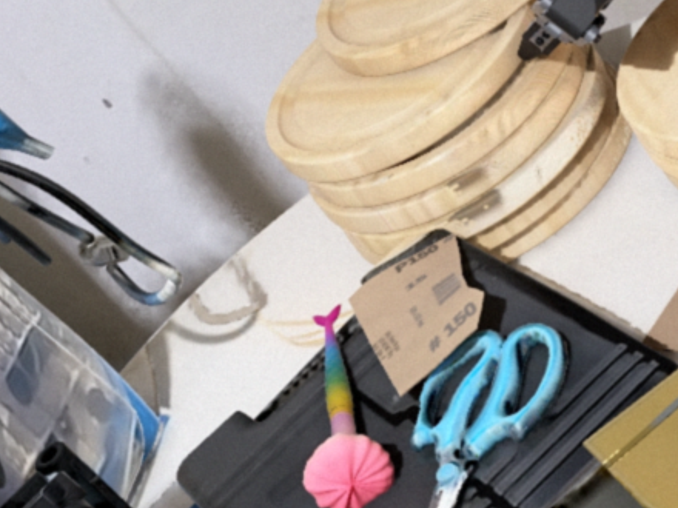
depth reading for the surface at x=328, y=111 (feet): 4.1
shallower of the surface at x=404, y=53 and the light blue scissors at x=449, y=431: light blue scissors at x=449, y=431
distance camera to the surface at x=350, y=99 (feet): 4.1
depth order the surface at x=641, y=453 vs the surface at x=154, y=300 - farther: surface at x=154, y=300
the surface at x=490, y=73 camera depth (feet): 3.9
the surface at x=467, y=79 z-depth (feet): 3.9
